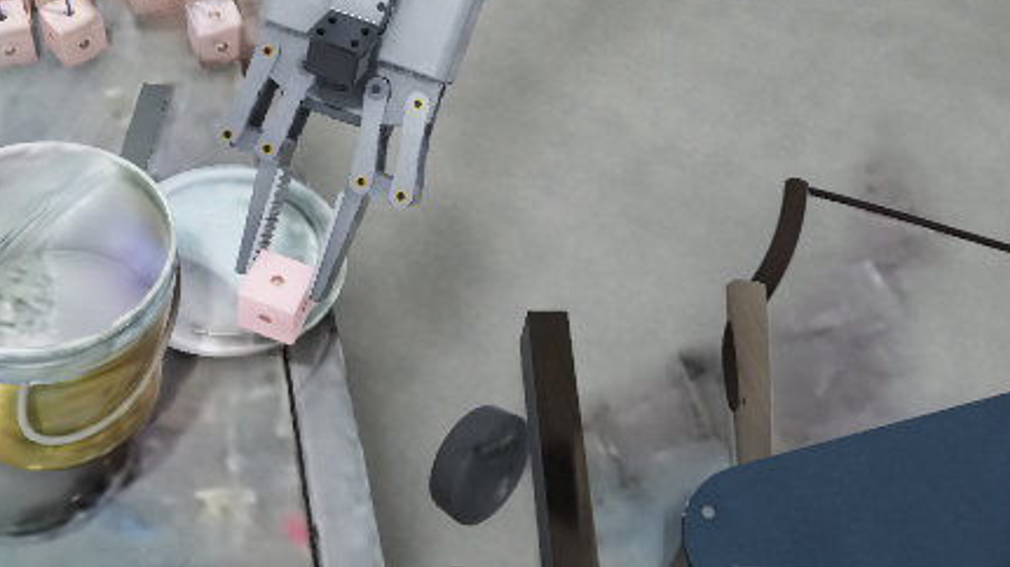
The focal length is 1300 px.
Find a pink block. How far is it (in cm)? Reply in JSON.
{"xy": [284, 294], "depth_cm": 62.1}
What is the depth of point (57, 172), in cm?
63.7
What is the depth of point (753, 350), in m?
1.528
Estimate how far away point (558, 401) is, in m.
1.290
